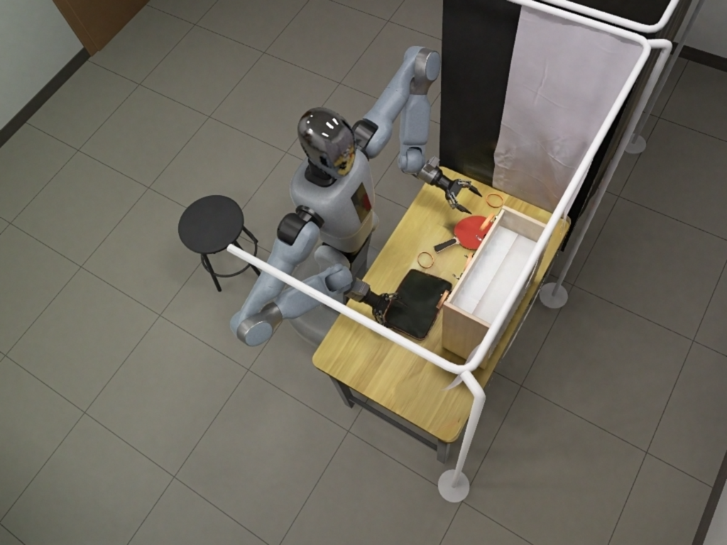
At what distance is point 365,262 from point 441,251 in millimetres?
398

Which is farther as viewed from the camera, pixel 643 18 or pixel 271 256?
pixel 643 18

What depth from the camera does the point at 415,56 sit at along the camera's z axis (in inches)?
80.94

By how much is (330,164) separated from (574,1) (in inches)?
70.63

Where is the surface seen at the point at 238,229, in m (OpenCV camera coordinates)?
(-0.592, -0.203, 2.826)

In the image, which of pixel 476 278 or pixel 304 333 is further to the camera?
pixel 304 333

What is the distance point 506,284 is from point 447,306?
0.828ft

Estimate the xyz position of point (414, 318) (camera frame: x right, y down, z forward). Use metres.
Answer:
(0.189, 0.174, 2.231)

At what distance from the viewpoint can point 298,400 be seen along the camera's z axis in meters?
2.92

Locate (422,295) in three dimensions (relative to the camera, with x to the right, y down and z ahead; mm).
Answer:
(225, 87, 2265)

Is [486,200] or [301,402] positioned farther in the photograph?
[301,402]

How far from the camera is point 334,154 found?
5.546 ft

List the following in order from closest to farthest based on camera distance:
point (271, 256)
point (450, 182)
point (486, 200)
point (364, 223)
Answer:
point (271, 256) < point (364, 223) < point (450, 182) < point (486, 200)

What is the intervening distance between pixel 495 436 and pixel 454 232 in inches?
40.13

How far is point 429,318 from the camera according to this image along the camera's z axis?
7.308 ft

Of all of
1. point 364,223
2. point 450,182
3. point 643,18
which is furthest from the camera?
point 643,18

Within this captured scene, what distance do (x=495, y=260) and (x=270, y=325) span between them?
2.530 feet

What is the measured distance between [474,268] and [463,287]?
0.260ft

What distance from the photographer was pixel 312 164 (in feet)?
6.03

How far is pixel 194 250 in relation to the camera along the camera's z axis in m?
2.81

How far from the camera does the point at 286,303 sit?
1966mm

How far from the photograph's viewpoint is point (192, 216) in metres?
2.88

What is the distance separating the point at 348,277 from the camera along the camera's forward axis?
6.747 feet
